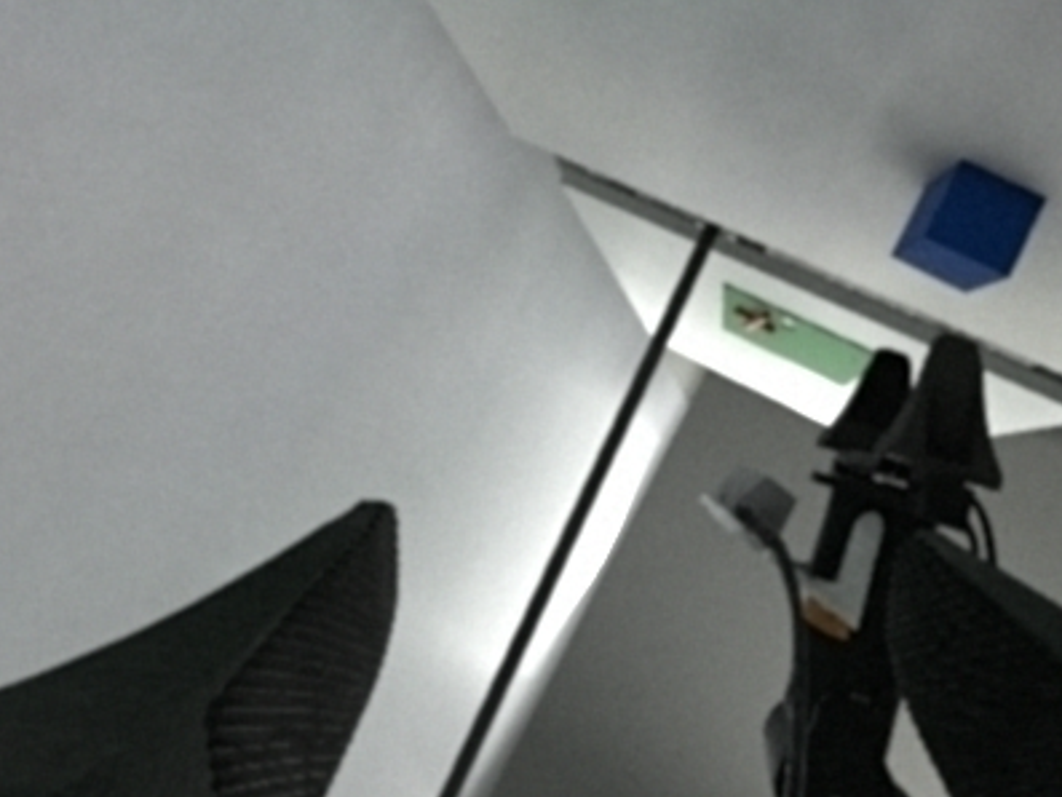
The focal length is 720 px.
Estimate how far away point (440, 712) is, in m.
1.768
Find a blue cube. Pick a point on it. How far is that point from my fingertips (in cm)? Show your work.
Where the fingertips would meet: pixel (644, 584), depth: about 11.0 cm
Blue cube: pixel (985, 223), depth: about 38.2 cm
Forward = object depth - fingertip depth = 38.2 - 11.0 = 27.2 cm
Right of the fingertips: about 20.1 cm
Down from the fingertips: about -9.2 cm
Straight-line distance = sqrt(forward^2 + right^2 + down^2) = sqrt(27.2^2 + 20.1^2 + (-9.2)^2) = 35.0 cm
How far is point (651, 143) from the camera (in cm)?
58.9
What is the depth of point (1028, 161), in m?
0.362
